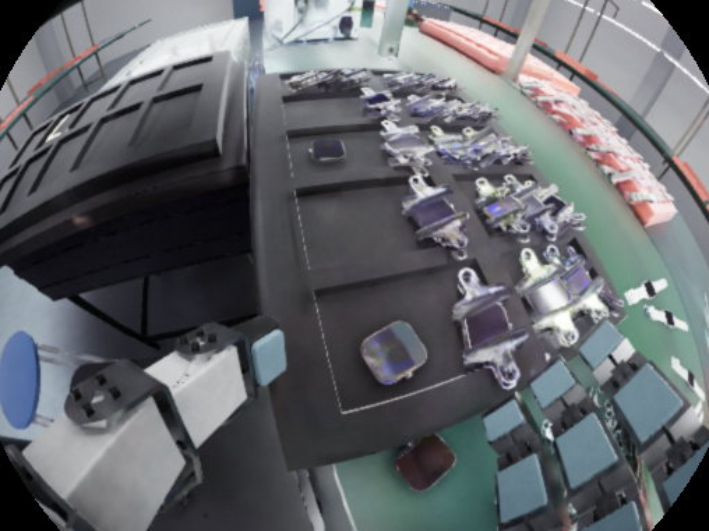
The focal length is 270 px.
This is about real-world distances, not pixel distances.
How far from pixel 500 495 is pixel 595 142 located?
0.791 m

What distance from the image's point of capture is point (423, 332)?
211 mm

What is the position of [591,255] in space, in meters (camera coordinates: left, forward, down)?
(-0.306, 0.261, -0.013)

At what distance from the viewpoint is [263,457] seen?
0.429 metres

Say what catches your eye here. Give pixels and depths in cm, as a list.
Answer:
- silver metal clip [475,138]: 32.5 cm
- black compartmented tray [110,148]: 26.2 cm
- red-orange holder [617,174]: 40.8 cm
- stool [62,363]: 61.8 cm

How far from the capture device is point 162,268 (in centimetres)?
46.3

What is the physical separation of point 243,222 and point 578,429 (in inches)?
19.21

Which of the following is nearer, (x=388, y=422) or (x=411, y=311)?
(x=388, y=422)

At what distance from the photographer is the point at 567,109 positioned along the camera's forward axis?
0.505 m

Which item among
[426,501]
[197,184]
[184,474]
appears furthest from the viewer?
[197,184]

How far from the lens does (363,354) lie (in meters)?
0.190

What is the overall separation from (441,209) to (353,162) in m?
0.124

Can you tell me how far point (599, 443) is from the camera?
6.0cm

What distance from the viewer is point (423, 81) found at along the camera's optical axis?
1.363 feet

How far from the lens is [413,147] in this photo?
0.290m

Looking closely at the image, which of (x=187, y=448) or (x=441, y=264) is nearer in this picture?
(x=187, y=448)

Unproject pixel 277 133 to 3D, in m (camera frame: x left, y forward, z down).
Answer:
(0.098, 0.310, -0.168)

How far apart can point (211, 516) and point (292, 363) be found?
0.542 metres
